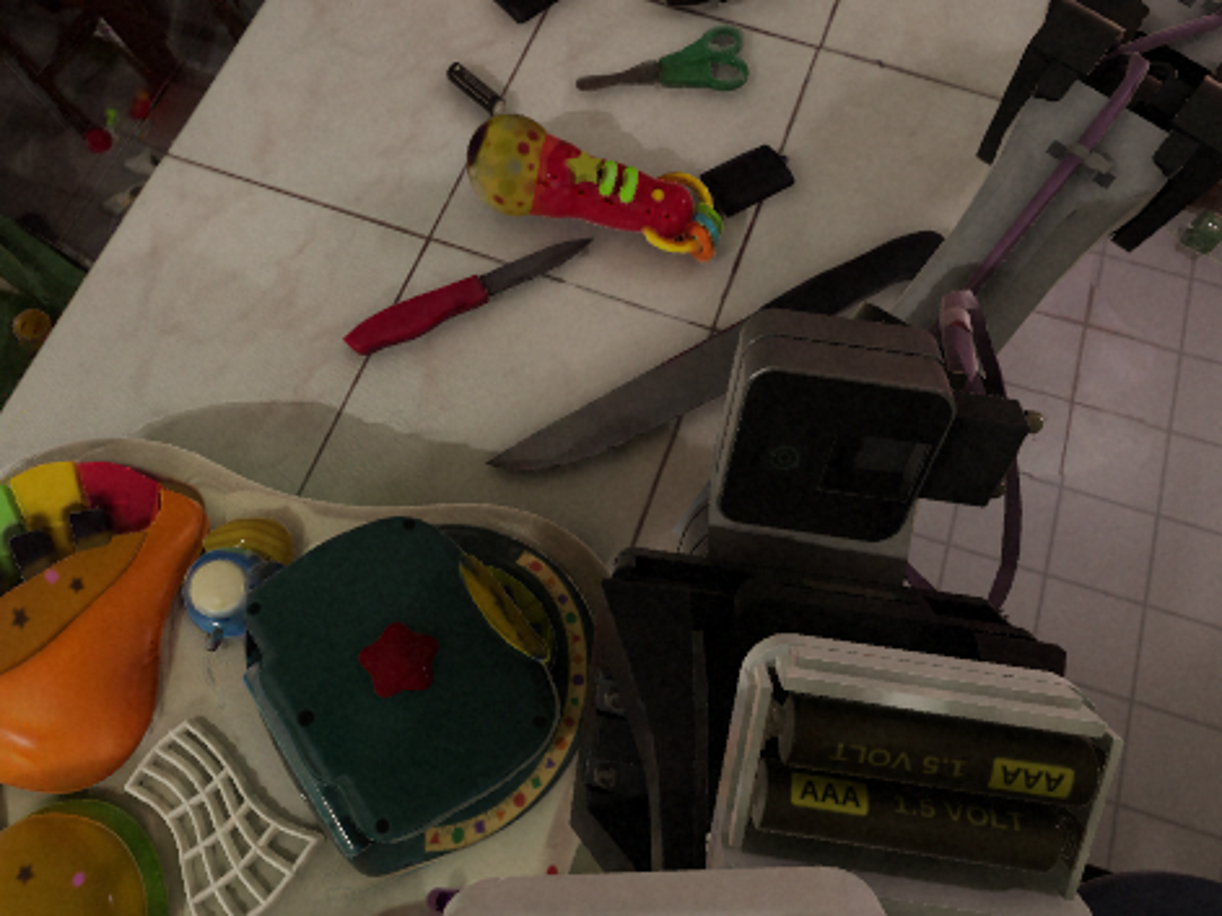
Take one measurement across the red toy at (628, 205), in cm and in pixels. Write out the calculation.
Real span: about 17.0 cm
Edges: (467, 148), (718, 237)
Span in pixels = sqrt((718 - 467)^2 + (237 - 148)^2) = 266 px
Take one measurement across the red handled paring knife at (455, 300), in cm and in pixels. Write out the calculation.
Real span: about 16.6 cm
Edges: (346, 344), (580, 251)
Span in pixels = sqrt((580 - 346)^2 + (344 - 251)^2) = 252 px
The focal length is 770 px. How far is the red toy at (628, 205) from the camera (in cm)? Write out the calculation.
Depth = focal length * real span / span in pixels = 770 * 17.0 / 266 = 49.2 cm
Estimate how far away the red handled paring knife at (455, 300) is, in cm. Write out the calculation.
Depth = focal length * real span / span in pixels = 770 * 16.6 / 252 = 50.7 cm
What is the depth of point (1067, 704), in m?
0.110
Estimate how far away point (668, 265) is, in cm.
52.6
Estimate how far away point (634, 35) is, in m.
0.582
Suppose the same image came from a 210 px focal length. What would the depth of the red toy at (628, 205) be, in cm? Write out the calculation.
Depth = focal length * real span / span in pixels = 210 * 17.0 / 266 = 13.4 cm
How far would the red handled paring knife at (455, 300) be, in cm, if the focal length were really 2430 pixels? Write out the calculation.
Depth = focal length * real span / span in pixels = 2430 * 16.6 / 252 = 160.1 cm
